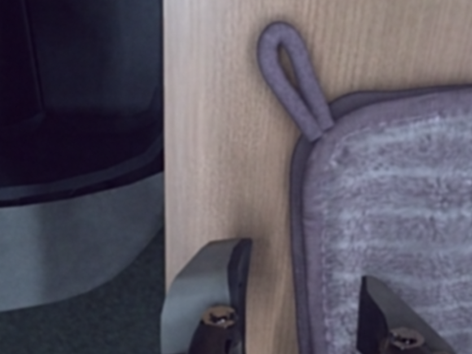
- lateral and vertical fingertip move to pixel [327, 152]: 1cm right / 4cm up
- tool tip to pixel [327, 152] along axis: 1cm
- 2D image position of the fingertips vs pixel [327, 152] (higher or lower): lower
